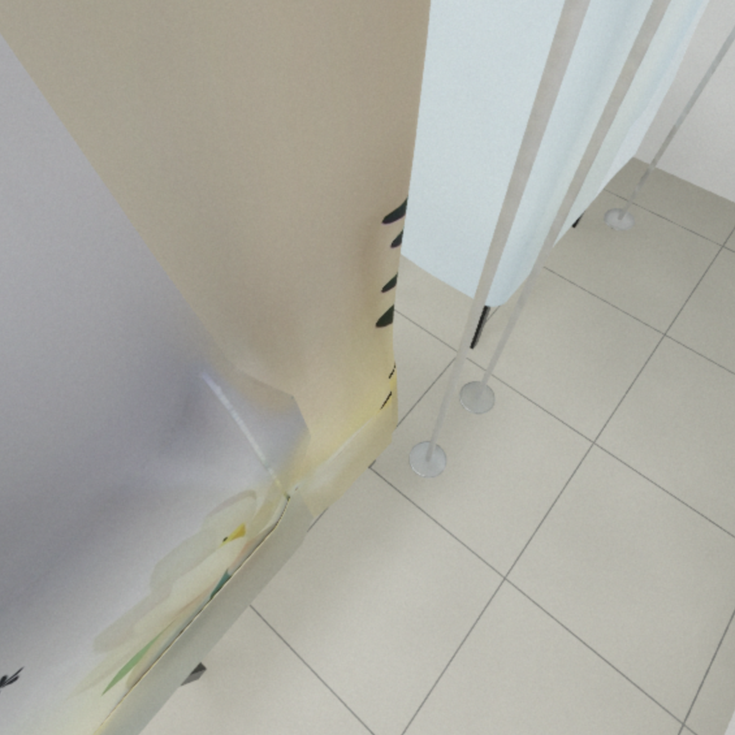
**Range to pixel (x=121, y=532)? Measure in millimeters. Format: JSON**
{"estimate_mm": 481}

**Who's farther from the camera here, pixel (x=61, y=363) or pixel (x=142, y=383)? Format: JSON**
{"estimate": "pixel (x=142, y=383)"}

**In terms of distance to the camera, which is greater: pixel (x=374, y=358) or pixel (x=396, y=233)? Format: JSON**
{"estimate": "pixel (x=374, y=358)"}

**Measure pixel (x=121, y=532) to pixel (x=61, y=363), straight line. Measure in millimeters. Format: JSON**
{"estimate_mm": 253}

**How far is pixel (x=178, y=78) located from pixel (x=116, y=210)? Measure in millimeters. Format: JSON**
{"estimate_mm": 92}

